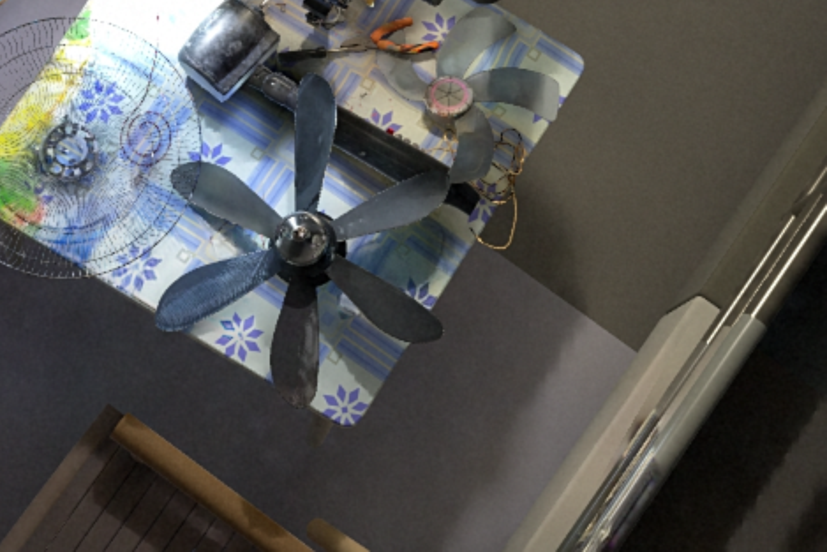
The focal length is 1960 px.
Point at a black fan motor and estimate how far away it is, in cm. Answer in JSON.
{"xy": [216, 62], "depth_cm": 369.5}
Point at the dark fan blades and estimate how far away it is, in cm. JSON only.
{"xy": [307, 254], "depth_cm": 355.4}
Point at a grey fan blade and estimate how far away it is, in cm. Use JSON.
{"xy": [489, 29], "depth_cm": 385.0}
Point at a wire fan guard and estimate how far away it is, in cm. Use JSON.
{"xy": [62, 131], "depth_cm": 374.7}
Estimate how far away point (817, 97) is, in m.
4.51
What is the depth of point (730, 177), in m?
4.55
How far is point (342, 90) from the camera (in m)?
3.81
